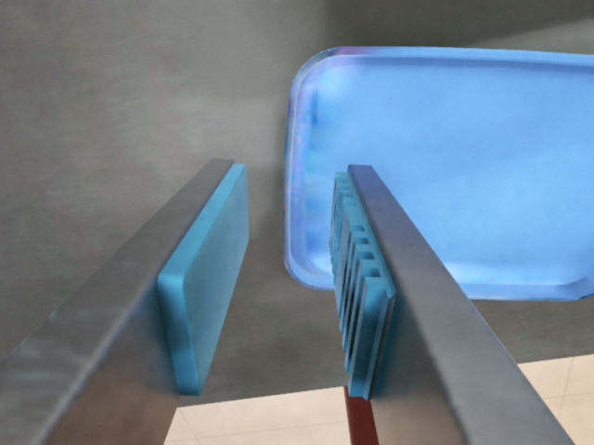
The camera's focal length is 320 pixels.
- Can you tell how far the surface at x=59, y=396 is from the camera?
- 2.3 cm
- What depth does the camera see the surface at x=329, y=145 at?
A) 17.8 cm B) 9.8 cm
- B
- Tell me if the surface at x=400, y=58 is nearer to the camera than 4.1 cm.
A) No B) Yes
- A
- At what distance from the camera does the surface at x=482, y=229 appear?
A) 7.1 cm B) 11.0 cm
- B
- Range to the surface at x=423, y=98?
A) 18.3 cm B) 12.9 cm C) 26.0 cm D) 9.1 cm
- D
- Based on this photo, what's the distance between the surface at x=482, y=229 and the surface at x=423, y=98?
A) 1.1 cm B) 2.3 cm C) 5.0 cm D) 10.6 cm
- C
